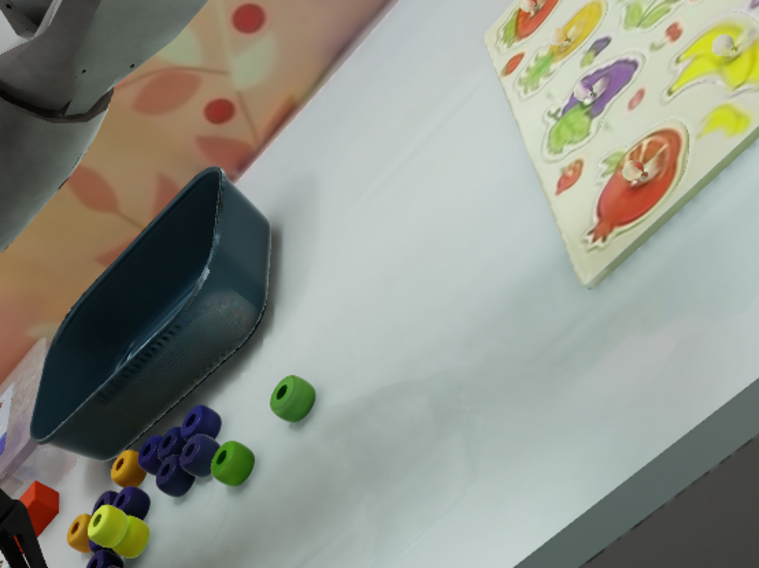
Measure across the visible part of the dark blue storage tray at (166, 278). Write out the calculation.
Real size ≈ 23.9 cm
Opposite edges: (43, 444), (263, 214)
Size in pixels = √((263 − 43)² + (444 − 214)²) = 318 px
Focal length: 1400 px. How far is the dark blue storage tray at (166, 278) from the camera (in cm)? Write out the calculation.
Distance = focal length × real size / size in pixels = 1400 × 23.9 / 318 = 105.2 cm
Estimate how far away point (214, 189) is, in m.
1.072
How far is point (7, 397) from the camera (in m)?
1.259
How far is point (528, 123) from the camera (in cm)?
81.0
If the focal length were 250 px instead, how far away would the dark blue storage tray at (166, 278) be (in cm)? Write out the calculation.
Distance = focal length × real size / size in pixels = 250 × 23.9 / 318 = 18.8 cm
